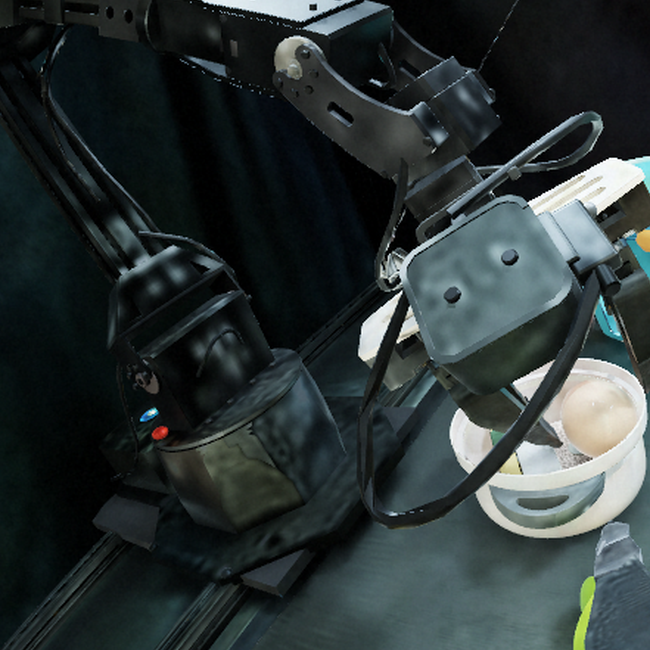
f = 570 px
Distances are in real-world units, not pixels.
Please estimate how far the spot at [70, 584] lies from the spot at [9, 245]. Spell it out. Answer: Thirty-two centimetres
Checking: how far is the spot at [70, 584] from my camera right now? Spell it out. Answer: Forty-one centimetres
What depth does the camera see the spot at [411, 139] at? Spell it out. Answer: Twenty centimetres
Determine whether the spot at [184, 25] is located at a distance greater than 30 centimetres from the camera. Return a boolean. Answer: False
